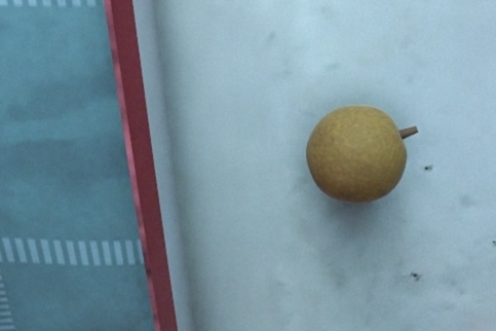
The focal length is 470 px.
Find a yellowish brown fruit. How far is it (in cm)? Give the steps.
Position in the image: (350, 173)
Opposite edges: (309, 137), (404, 170)
Size in the image = sqrt((404 - 309)^2 + (170 - 137)^2) = 101 px
Actual size ≈ 2.7 cm
Depth = focal length * actual size / size in the image = 470 * 2.7 / 101 = 12.6 cm
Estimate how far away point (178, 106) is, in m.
0.15
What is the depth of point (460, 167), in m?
0.16
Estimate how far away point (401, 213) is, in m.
0.16
